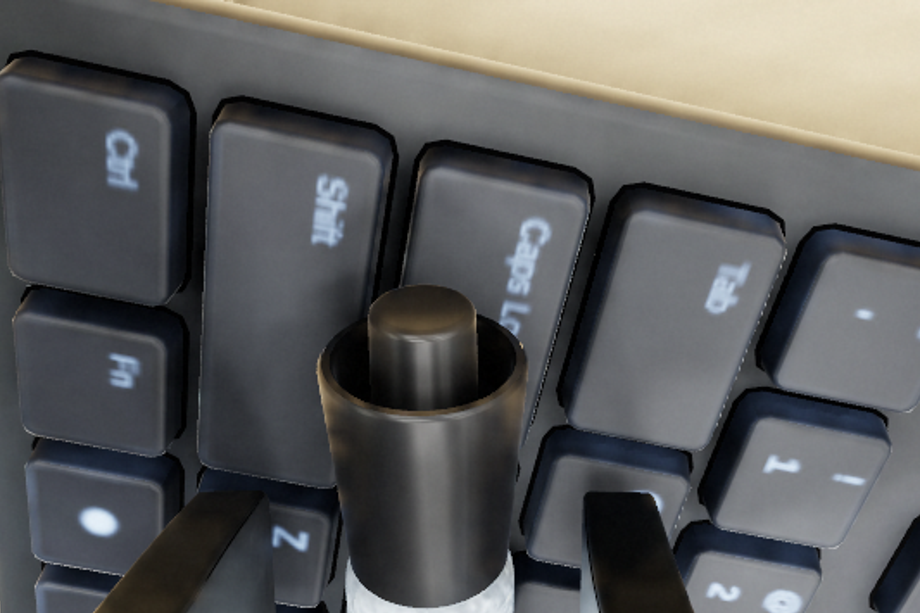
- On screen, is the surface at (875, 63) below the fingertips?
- no
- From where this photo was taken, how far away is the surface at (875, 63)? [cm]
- 10.2 cm
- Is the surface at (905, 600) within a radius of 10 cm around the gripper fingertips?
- yes
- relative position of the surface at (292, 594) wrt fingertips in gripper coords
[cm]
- left 1.7 cm; down 0.7 cm; forward 0.9 cm
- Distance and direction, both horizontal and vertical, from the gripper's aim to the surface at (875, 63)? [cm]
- right 4.8 cm; up 5.4 cm
